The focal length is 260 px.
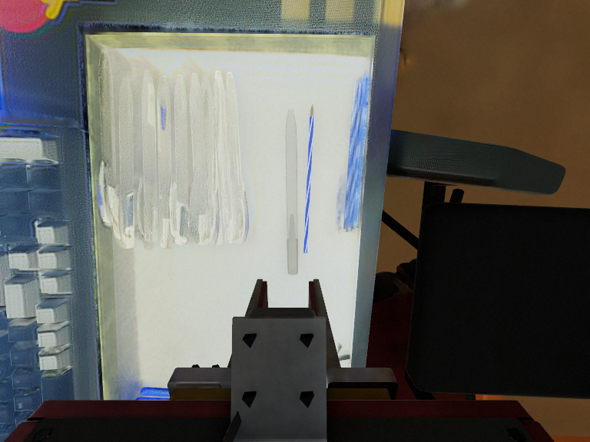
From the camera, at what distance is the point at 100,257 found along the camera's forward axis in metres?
0.200

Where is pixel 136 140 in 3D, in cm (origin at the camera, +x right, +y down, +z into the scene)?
(-12.5, -6.3, 20.3)

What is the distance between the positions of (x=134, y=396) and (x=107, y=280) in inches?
4.35

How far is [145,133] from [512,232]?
0.630 meters

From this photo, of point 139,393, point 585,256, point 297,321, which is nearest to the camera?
point 297,321

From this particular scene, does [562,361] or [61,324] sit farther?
[562,361]

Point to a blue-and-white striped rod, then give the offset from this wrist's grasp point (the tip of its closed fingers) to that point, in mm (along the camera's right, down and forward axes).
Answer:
(305, 236), offset (13, -37, 36)

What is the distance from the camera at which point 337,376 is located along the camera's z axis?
96 millimetres

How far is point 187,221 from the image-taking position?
20.5 cm

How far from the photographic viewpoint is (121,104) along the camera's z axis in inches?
7.37

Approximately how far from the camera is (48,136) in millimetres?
188

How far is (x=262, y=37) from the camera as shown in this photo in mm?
185

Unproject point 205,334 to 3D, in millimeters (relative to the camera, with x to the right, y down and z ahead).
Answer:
(-77, 98, 222)

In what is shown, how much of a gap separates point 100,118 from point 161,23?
85mm

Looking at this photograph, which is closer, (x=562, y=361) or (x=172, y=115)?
(x=172, y=115)

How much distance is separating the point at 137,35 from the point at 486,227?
60.3 centimetres

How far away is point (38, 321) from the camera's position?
195mm

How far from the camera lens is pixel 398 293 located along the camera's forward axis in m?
0.857
